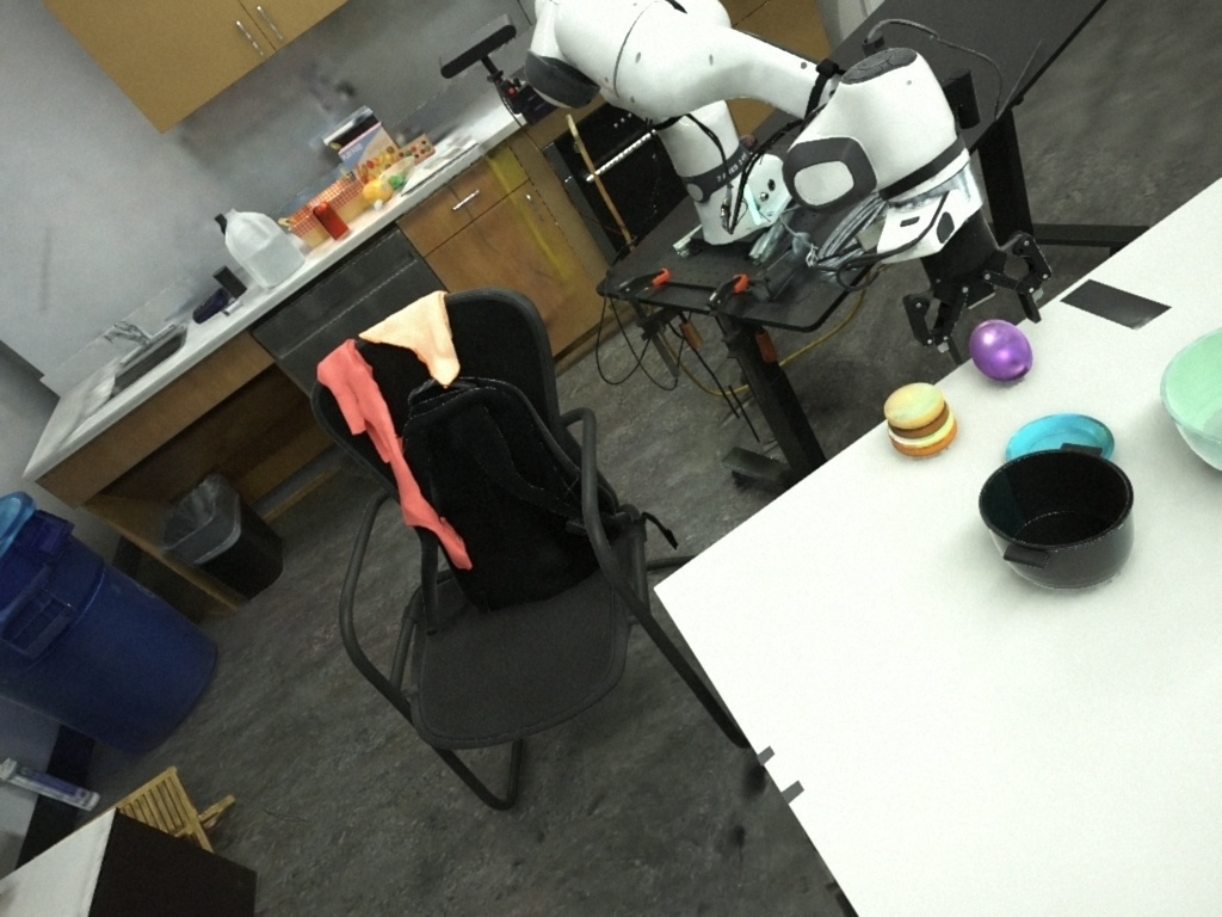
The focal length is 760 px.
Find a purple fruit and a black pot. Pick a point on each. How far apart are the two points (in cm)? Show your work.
Purple fruit: pixel (991, 344), depth ≈ 86.1 cm
Black pot: pixel (1072, 512), depth ≈ 73.7 cm
Difference in the image plane ≈ 18.3 cm
Depth difference = 86.1 - 73.7 = 12.4 cm
Distance = √(difference in the image plane² + depth difference²) = √(18.3² + 12.4²) = 22.1 cm
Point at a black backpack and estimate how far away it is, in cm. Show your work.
Location: (508, 509)
Opposite edges: (485, 378), (512, 606)
Span in the image = √((512 - 485)² + (606 - 378)²) = 230 px
True span ≈ 46.3 cm
Distance from the camera = focal length × true span / span in the image = 760 × 46.3 / 230 = 153.0 cm
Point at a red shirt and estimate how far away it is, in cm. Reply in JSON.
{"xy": [350, 397], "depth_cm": 151.6}
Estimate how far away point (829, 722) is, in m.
0.72
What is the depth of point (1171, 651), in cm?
62.0
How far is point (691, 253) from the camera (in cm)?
152.2
